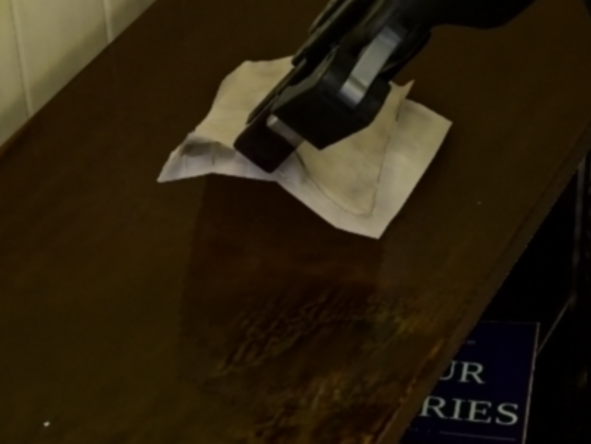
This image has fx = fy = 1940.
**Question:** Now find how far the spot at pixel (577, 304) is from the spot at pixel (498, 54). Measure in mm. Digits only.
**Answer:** 155

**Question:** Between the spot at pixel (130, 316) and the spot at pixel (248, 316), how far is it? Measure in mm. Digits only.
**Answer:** 53

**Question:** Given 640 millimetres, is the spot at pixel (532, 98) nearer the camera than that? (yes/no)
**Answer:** No.

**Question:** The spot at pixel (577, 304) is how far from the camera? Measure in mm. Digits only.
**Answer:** 1098

